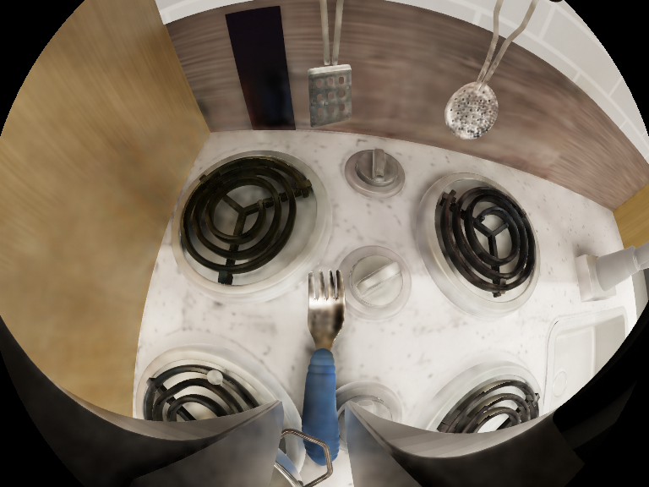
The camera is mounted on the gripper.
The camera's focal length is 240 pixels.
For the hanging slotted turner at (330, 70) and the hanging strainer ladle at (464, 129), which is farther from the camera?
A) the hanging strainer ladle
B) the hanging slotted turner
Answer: A)
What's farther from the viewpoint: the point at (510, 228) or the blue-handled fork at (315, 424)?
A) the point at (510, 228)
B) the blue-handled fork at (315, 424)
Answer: A)
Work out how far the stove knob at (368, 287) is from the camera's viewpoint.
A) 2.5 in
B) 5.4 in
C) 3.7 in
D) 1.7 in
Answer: B)
